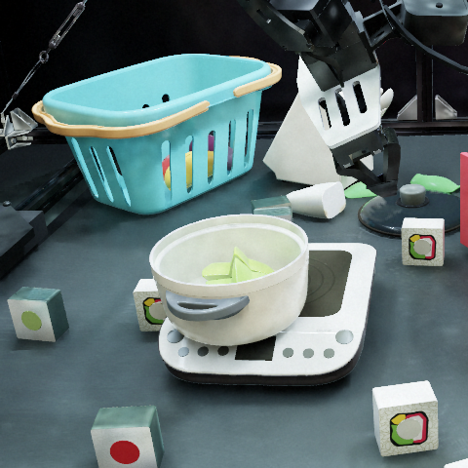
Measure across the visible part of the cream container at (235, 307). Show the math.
Real size ≈ 10.7 cm
Endpoints: (157, 288), (308, 271)
Size in the image = √((308 - 157)² + (288 - 271)²) = 152 px
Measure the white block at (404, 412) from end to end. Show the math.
Real size ≈ 4.3 cm
Endpoints: (401, 384), (410, 452)
Size in the image = √((410 - 401)² + (452 - 384)²) = 69 px
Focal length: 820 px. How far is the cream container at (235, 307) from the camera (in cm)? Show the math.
Distance = focal length · real size / size in the image = 820 · 10.7 / 152 = 57.7 cm
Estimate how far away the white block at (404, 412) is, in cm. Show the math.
Distance = focal length · real size / size in the image = 820 · 4.3 / 69 = 51.1 cm
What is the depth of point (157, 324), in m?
0.673
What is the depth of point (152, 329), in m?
0.675
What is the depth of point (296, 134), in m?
0.917
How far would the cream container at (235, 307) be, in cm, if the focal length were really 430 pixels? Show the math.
Distance = focal length · real size / size in the image = 430 · 10.7 / 152 = 30.3 cm
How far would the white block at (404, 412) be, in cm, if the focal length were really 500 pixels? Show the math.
Distance = focal length · real size / size in the image = 500 · 4.3 / 69 = 31.2 cm
